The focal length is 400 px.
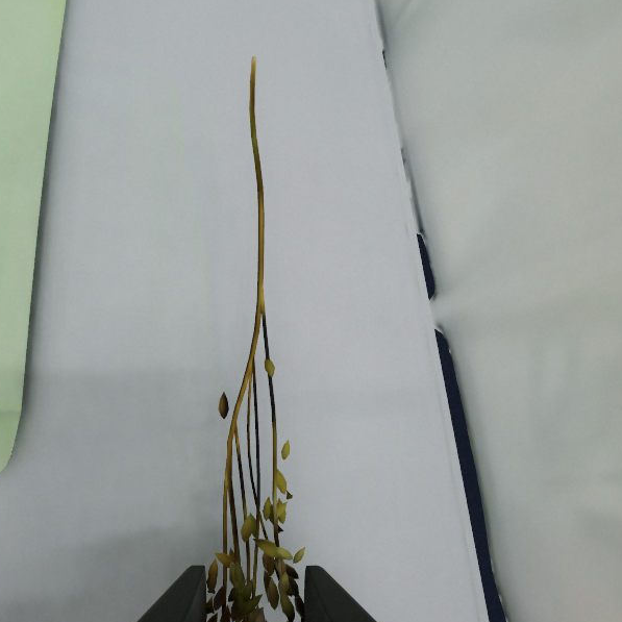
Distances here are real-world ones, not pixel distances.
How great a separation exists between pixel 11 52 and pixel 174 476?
0.158 metres

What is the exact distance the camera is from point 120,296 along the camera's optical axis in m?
0.131

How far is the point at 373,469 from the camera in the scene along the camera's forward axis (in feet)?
0.490

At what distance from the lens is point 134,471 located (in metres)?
0.112

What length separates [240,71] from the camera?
192 mm

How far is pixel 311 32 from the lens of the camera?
0.220m

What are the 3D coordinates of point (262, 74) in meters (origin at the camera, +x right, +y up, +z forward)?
(-0.026, 0.102, 0.197)

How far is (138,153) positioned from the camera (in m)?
0.155

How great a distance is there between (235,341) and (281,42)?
0.492ft

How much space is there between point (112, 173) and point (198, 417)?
9.6 centimetres

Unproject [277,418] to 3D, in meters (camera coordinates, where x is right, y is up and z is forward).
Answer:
(-0.014, -0.041, 0.140)

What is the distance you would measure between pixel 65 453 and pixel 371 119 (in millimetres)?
200

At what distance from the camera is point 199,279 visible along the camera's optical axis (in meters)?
0.147

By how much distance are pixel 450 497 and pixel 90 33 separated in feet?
0.767

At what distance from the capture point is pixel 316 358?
15.6cm

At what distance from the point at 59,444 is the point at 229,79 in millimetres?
165

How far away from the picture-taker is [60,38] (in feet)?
0.519

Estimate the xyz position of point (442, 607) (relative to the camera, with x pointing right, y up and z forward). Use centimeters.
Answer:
(4.8, -11.3, 14.1)
